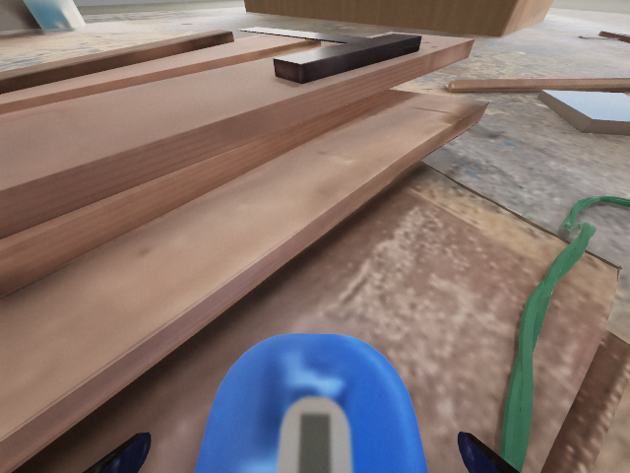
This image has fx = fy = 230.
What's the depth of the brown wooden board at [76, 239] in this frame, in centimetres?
10.8 centimetres
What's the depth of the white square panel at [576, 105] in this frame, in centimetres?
34.3 centimetres
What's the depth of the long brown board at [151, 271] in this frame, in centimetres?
10.3 centimetres
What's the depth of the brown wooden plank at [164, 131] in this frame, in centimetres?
12.0 centimetres
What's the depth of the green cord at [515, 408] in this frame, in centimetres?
8.7 centimetres
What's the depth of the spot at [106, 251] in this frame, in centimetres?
11.4 centimetres
